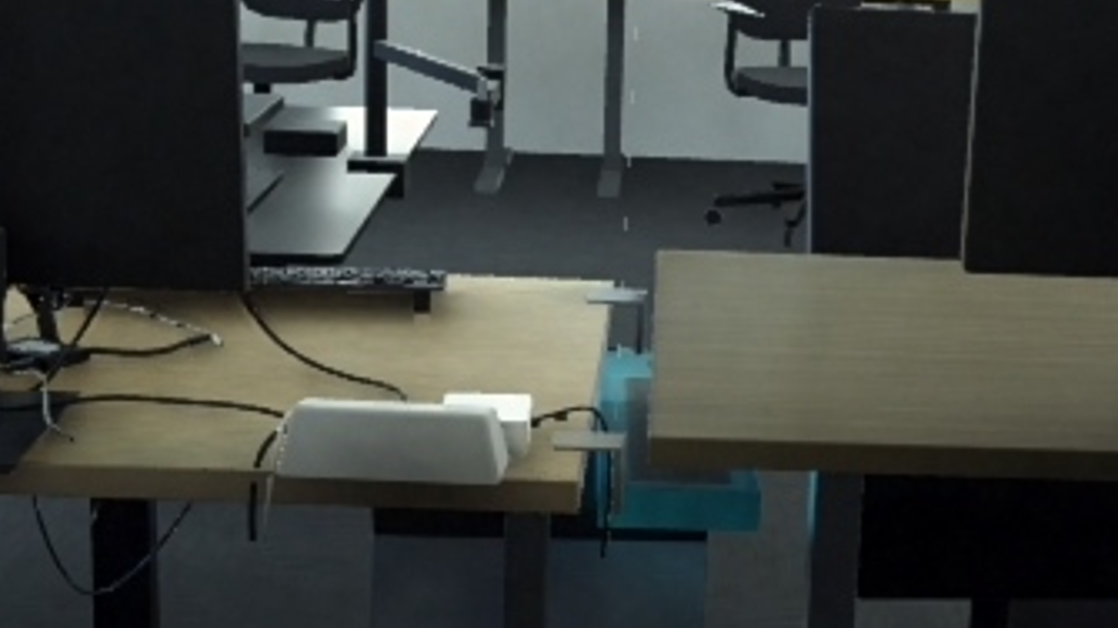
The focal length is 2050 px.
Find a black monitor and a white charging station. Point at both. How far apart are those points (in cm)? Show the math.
Black monitor: pixel (51, 65), depth ≈ 177.5 cm
White charging station: pixel (452, 449), depth ≈ 176.2 cm
Difference in the image plane ≈ 48.1 cm
Depth difference = 177.5 − 176.2 = 1.3 cm
Straight-line distance = √(difference in the image plane² + depth difference²) = √(48.1² + 1.3²) = 48.1 cm
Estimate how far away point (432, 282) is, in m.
2.32
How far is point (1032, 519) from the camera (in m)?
2.29
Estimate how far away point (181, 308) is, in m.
2.29
